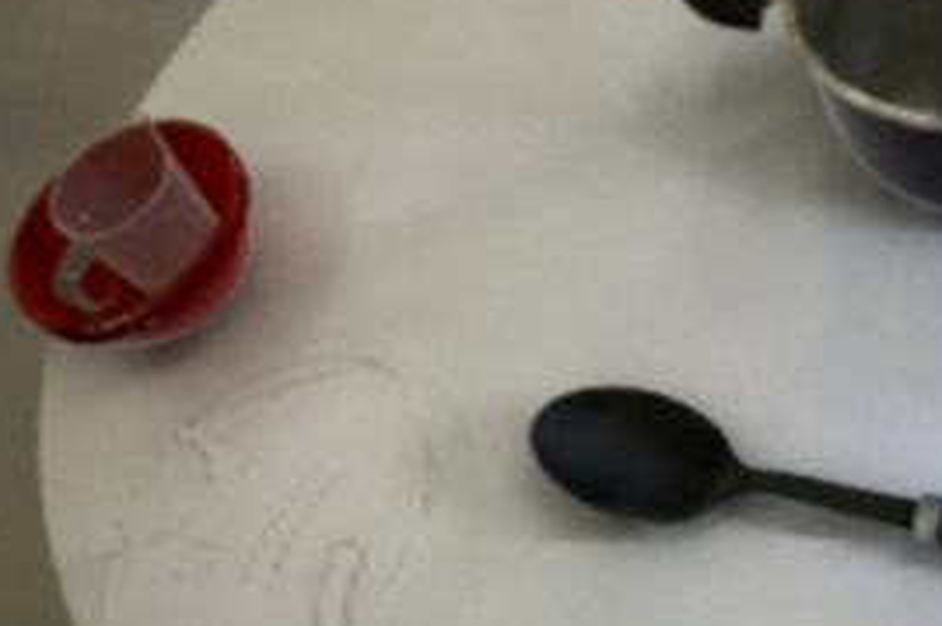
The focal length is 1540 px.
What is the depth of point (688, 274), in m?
0.890
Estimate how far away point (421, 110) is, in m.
1.039
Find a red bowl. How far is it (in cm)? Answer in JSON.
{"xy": [211, 295], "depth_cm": 95.8}
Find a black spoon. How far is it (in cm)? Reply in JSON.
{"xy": [618, 428], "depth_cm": 82.7}
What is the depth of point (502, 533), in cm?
83.8
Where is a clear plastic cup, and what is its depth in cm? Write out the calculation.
Position in the image: (166, 225)
Edges: (59, 260), (188, 175)
Span in the image = sqrt((188 - 59)^2 + (260 - 175)^2) = 154 px
True span: about 9.2 cm
Depth = focal length * true span / span in the image = 1540 * 9.2 / 154 = 92.0 cm
